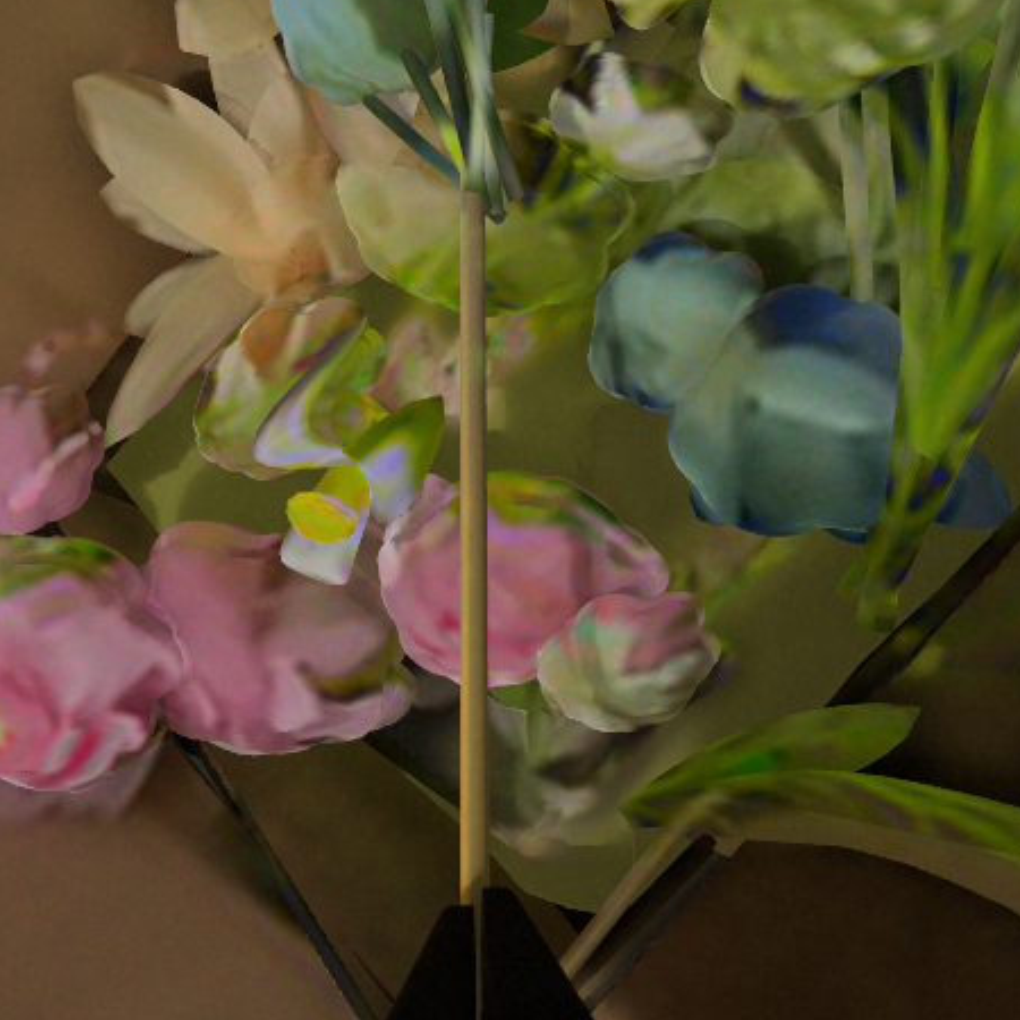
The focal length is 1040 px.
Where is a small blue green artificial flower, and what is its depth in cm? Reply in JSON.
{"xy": [808, 420], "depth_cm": 13.8}
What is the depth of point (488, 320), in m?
0.188
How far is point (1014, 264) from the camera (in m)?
0.123
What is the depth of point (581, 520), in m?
0.142
